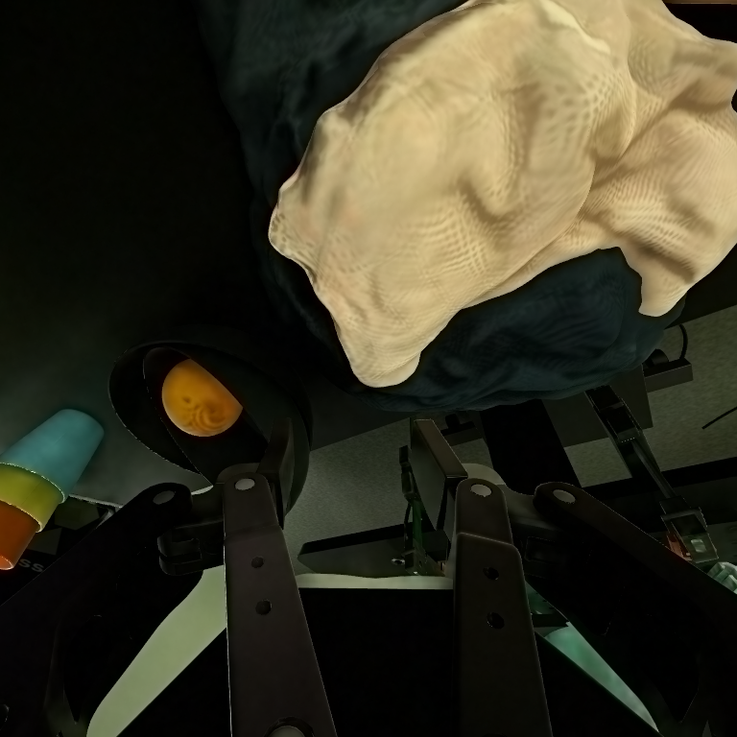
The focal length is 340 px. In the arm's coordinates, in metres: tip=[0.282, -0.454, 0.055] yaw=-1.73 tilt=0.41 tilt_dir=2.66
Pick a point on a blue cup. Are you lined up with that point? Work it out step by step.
Blue cup: at (44, 451)
Spot straight below the gripper: (362, 358)
Error right in the image ≈ -0.315 m
Error up in the image ≈ -0.175 m
Image right, in the arm's axes = (cos(yaw), sin(yaw)) = (cos(-1.73), sin(-1.73)) = (-0.159, -0.987)
Image up, in the arm's axes = (-sin(yaw), cos(yaw)) = (0.987, -0.159)
Move = error right × image right + error up × image up = -0.315 × (-0.159, -0.987) + (-0.175) × (0.987, -0.159) = (-0.123, 0.339) m
New position = tip + move = (0.282, -0.454) + (-0.123, 0.339) = (0.159, -0.115) m
Distance to move = √((-0.123)² + 0.339²) = 0.361 m
Lined up (within 0.02 m)? 0.361 ≥ 0.02, so no
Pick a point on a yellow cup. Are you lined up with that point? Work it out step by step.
Yellow cup: at (44, 496)
Spot straight below the gripper: (362, 358)
Error right in the image ≈ -0.299 m
Error up in the image ≈ -0.198 m
Image right, in the arm's axes = (cos(yaw), sin(yaw)) = (cos(-1.73), sin(-1.73)) = (-0.159, -0.987)
Image up, in the arm's axes = (-sin(yaw), cos(yaw)) = (0.987, -0.159)
Move = error right × image right + error up × image up = -0.299 × (-0.159, -0.987) + (-0.198) × (0.987, -0.159) = (-0.148, 0.327) m
New position = tip + move = (0.282, -0.454) + (-0.148, 0.327) = (0.134, -0.127) m
Distance to move = √((-0.148)² + 0.327²) = 0.359 m
Lined up (within 0.02 m)? 0.359 ≥ 0.02, so no
